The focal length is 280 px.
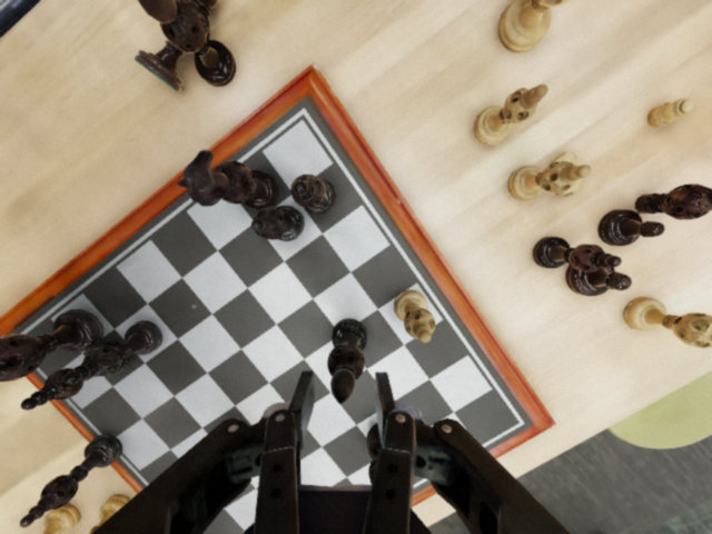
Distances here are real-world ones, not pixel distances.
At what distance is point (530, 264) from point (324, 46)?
0.25 m

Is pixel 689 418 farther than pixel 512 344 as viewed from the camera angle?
Yes

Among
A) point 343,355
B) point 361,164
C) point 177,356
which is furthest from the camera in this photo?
point 177,356

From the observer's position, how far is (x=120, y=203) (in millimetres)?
248

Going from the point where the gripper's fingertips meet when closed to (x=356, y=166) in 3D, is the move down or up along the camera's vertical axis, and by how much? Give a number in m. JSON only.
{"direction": "up", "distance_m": 0.149}

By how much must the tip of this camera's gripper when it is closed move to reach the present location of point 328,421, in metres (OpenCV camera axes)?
(-0.018, 0.071, 0.088)

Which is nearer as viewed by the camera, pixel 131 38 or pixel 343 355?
pixel 343 355

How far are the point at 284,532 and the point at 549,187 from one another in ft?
0.78

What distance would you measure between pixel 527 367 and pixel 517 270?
95 millimetres

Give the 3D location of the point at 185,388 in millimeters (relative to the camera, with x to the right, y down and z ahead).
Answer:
(-154, 110, 254)

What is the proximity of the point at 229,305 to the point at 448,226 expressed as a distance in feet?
0.66

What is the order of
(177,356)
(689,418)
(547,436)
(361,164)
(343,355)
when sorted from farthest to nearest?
1. (689,418)
2. (547,436)
3. (177,356)
4. (361,164)
5. (343,355)

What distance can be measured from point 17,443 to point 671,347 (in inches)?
25.58

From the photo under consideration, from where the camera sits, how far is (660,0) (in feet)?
0.71

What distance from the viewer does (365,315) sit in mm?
240

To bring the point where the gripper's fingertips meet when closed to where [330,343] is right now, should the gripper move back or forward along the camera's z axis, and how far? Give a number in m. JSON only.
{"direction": "forward", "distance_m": 0.076}

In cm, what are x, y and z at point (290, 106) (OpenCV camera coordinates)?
(-5.0, -12.3, 21.5)

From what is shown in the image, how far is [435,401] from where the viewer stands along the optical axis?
0.25m

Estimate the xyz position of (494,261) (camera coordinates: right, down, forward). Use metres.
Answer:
(0.124, -0.004, 0.251)

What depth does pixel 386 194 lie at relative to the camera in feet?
0.74

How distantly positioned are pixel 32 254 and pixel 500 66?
0.44m

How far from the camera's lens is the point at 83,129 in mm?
239

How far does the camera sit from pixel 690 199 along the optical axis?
0.20 meters

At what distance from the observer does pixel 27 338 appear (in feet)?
0.65

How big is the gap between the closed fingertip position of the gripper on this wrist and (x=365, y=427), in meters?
0.12

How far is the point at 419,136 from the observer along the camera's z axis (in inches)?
9.26

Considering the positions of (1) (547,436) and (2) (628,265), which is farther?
(1) (547,436)
